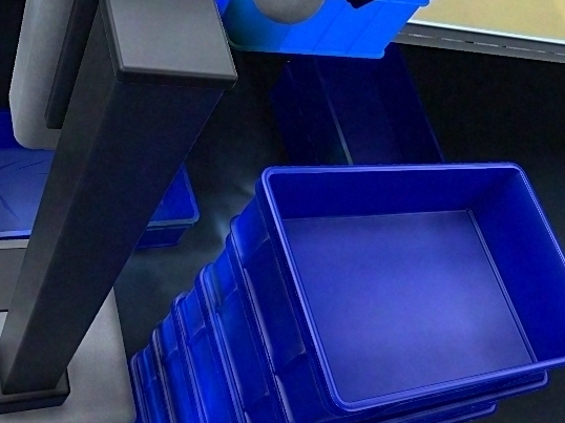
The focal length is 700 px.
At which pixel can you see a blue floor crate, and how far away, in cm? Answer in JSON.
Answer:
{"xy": [452, 273], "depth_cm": 134.3}

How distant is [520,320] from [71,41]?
3.279 feet

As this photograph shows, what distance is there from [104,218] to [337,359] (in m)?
0.501

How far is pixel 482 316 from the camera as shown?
52.04 inches

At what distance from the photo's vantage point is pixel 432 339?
1240 mm

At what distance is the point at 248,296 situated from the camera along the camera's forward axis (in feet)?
3.675

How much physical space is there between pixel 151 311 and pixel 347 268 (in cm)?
77.5

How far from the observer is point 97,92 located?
65.5cm

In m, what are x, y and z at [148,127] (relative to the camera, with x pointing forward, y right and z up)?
(0.665, -0.127, 0.078)

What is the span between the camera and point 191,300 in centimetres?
132.5

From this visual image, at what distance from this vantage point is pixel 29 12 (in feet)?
2.458

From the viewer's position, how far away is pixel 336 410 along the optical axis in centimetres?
93.9

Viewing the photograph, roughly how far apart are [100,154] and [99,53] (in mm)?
97

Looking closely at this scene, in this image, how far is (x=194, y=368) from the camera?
132.2cm

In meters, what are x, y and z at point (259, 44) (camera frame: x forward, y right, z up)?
(1.279, -0.042, 0.296)
